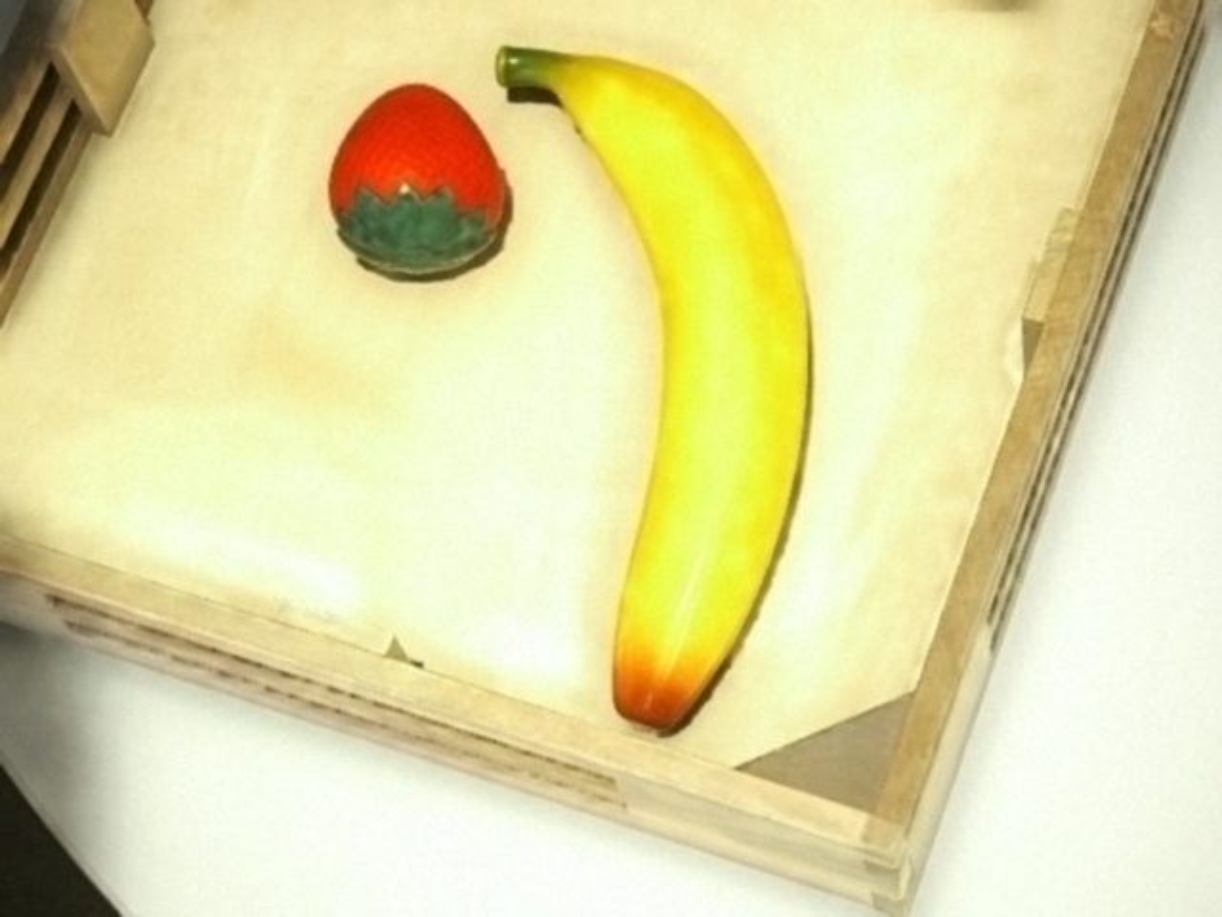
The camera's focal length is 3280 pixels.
How wide does the red strawberry measure (cm)? A rough figure will do. Leave out the unit. 4
Looking at this photo, what's the depth of the yellow banana (cm)? A rough figure will do. Leave out the unit. 77
